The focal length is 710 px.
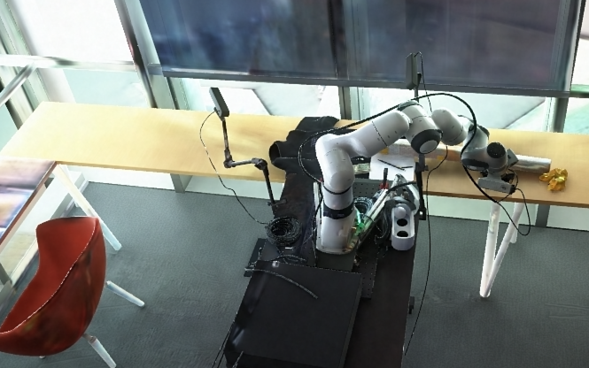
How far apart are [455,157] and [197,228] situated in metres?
1.623

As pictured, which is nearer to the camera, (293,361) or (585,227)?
(293,361)

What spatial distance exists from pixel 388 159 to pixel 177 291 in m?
1.353

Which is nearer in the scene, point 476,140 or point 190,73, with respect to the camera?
point 476,140

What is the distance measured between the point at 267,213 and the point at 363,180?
1152 millimetres

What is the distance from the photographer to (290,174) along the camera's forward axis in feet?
10.314

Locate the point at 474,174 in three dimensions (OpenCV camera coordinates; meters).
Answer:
(0.800, -0.041, 3.138)

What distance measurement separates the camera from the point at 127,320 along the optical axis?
3661mm

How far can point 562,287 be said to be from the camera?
3483 mm

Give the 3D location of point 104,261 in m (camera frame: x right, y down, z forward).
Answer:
(-0.907, 0.371, 3.422)

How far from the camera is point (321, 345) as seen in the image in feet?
7.780

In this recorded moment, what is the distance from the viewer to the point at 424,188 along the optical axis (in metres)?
3.110

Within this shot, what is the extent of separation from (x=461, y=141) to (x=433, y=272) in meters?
1.183

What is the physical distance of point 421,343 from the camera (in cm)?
334.8

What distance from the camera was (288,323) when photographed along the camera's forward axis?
8.036 ft

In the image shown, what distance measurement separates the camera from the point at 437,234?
383.1 cm

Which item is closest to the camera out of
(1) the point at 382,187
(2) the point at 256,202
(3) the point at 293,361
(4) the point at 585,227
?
(3) the point at 293,361
